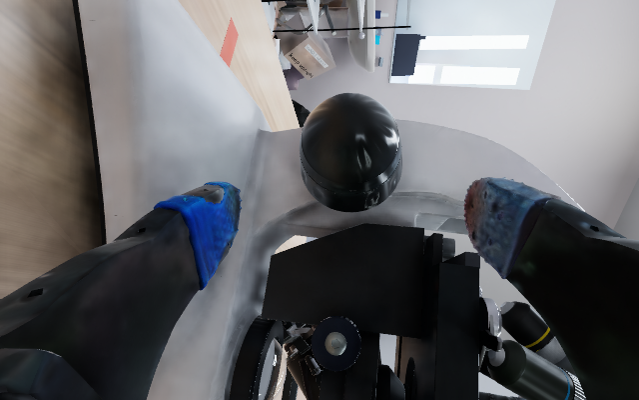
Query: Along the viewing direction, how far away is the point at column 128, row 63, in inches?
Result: The depth is 5.4 in.
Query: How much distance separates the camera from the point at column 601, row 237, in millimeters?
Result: Looks like 76 mm.
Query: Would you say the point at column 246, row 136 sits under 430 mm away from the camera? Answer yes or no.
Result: yes
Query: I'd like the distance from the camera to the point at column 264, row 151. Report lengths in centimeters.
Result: The depth is 21.4 cm.
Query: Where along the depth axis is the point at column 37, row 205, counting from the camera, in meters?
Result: 0.138 m or so.
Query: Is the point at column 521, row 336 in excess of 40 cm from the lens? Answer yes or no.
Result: no
